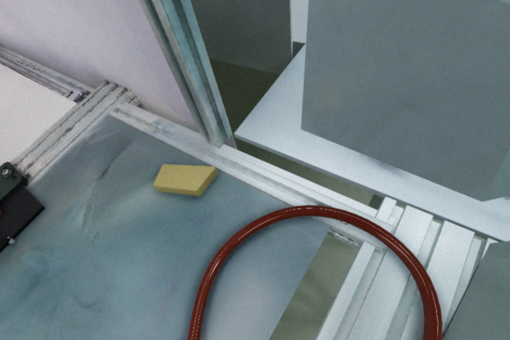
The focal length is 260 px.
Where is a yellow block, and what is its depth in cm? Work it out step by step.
Position in the image: (192, 185)
Endpoints: (155, 178), (212, 181)
Apparent span = √((212 − 155)² + (181 − 178)²) = 57 px
Actual span ≈ 7.0 cm
Depth = focal length × actual span / apparent span = 260 × 7.0 / 57 = 31.9 cm
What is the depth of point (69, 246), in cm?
32.4
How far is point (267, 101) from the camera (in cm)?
37.8
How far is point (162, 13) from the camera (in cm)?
21.2
